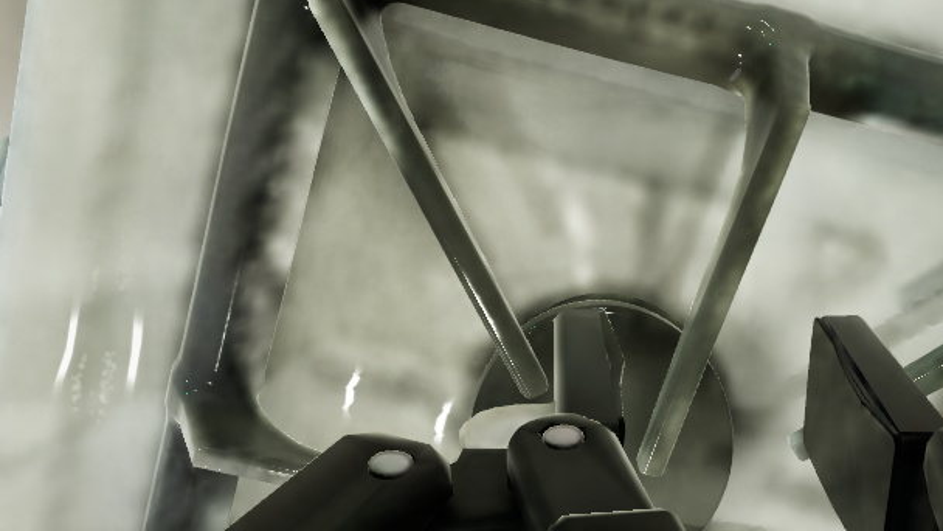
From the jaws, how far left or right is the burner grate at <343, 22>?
Left: 6.4 centimeters.

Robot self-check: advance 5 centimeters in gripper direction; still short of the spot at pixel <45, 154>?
Yes.

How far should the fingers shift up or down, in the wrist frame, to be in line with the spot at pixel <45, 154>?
Up: 0.6 centimeters.

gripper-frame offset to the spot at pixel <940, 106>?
Right: 7.0 centimeters / up: 1.7 centimeters / forward: 11.0 centimeters.

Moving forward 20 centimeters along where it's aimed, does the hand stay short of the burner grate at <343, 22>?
No.

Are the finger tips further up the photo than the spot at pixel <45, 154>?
No.

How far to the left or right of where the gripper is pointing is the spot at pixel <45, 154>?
Left: 13.9 centimeters.

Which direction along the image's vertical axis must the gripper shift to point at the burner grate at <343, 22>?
Up.

